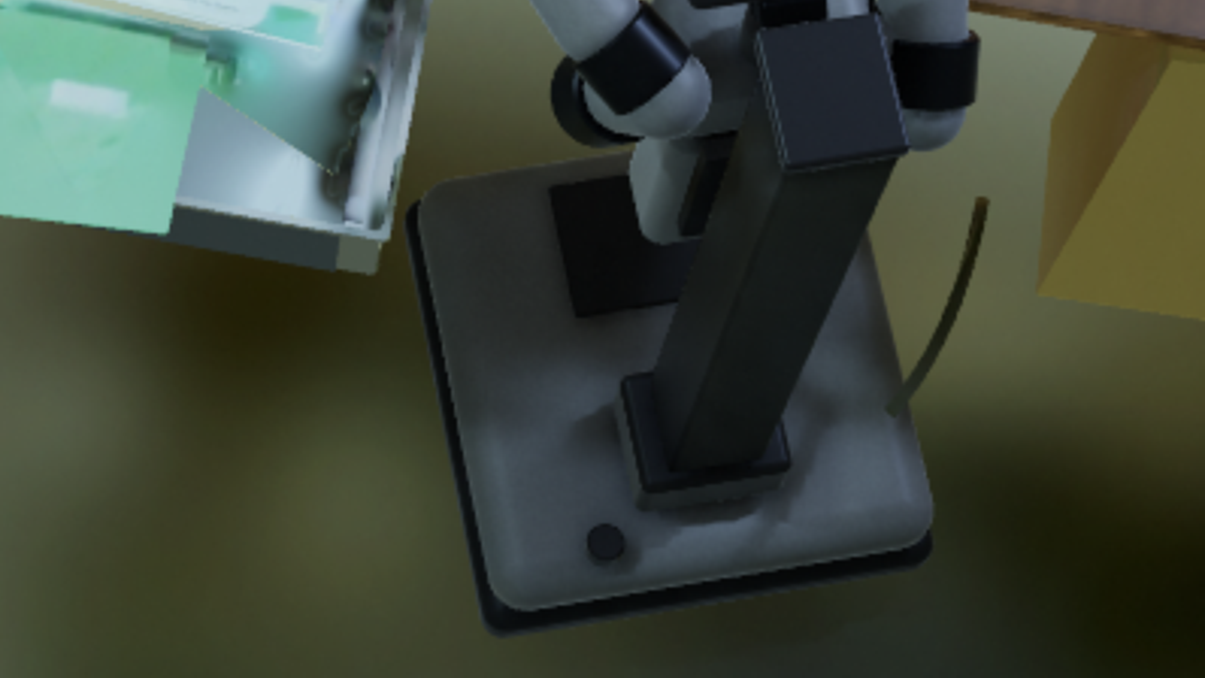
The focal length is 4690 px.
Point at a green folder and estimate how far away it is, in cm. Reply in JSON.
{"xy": [107, 83], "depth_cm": 447.8}
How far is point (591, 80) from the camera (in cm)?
409.2
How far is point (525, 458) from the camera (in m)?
4.903
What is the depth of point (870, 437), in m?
4.920
